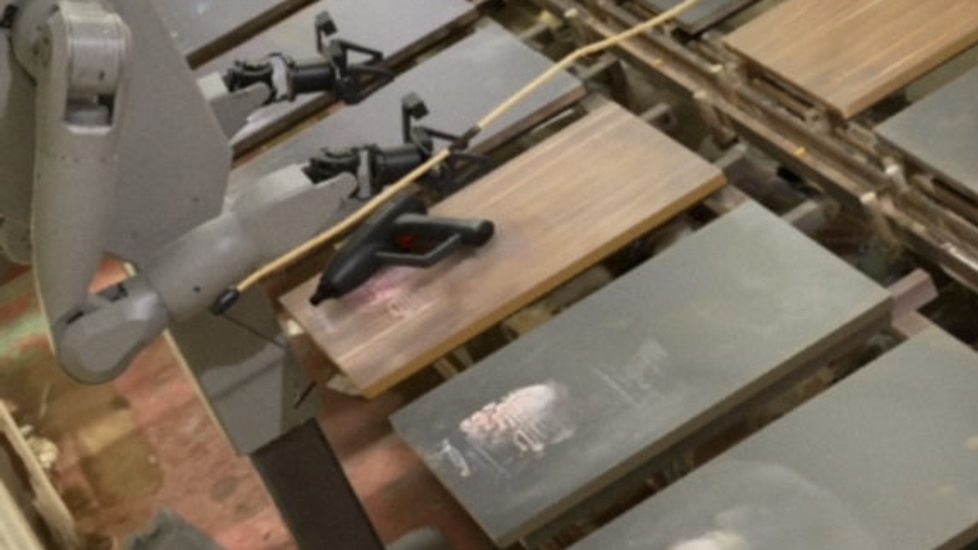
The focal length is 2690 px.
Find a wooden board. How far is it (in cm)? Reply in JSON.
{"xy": [619, 200], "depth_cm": 403.6}
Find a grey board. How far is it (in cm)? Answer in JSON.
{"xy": [852, 501], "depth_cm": 318.2}
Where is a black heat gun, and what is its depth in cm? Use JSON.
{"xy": [385, 236], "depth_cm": 412.8}
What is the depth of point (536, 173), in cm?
422.2
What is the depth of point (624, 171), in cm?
410.9
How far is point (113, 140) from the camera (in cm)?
378.6
